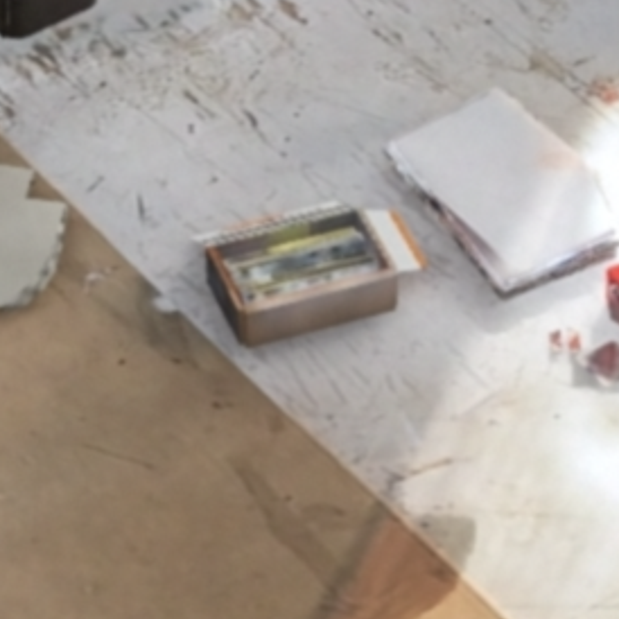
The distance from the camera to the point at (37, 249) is 1.5 metres.
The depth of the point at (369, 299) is 1.5 metres.
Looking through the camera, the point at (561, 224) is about 1.6 metres away.
